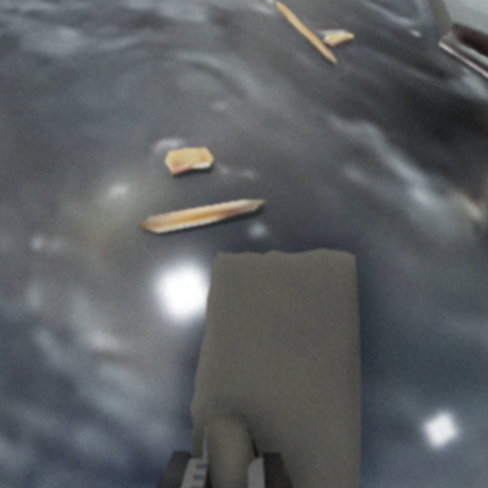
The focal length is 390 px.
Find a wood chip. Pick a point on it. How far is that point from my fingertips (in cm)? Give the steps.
Where the fingertips would meet: pixel (227, 479), depth ≈ 7.2 cm
Wood chip: pixel (201, 160), depth ≈ 11.6 cm
Ahead = object depth - fingertip depth = 11.6 - 7.2 = 4.4 cm
Right of the fingertips ≈ -1.0 cm
Down from the fingertips ≈ -7.7 cm
Distance = sqrt(ahead^2 + right^2 + down^2) = sqrt(4.4^2 + (-1.0)^2 + (-7.7)^2) = 8.9 cm
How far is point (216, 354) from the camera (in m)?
0.087
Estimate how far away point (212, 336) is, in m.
0.089
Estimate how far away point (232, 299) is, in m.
0.092
